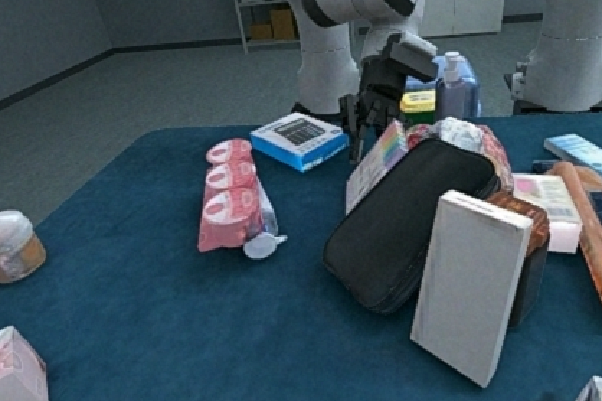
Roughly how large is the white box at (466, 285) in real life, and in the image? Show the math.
Real size ≈ 15.5 cm
Endpoints: (447, 363), (488, 203)
Size in pixels = sqrt((488 - 447)^2 + (363 - 203)^2) = 165 px
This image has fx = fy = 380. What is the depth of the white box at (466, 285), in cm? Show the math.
Depth = focal length * real size / size in pixels = 380 * 15.5 / 165 = 35.7 cm
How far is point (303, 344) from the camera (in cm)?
40.3
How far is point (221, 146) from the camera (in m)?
0.624
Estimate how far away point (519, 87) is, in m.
0.871
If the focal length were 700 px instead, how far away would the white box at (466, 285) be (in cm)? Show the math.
Depth = focal length * real size / size in pixels = 700 * 15.5 / 165 = 65.8 cm
